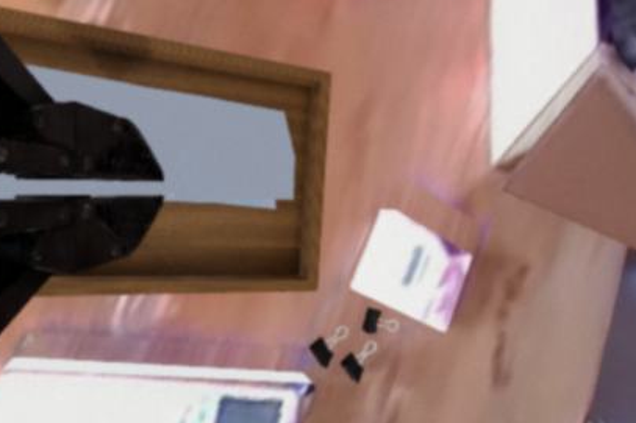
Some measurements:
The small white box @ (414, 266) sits two hundred thirty-two millimetres from the gripper's fingertips.
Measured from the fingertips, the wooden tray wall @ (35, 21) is one hundred nineteen millimetres away.
